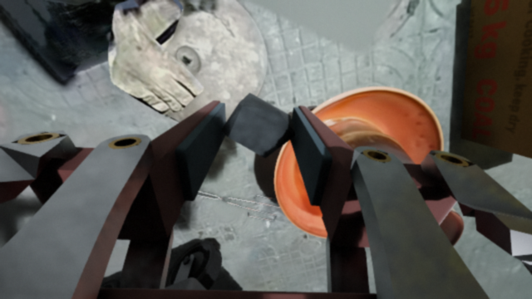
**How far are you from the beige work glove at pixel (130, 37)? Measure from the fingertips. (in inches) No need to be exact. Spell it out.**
Thirteen inches.

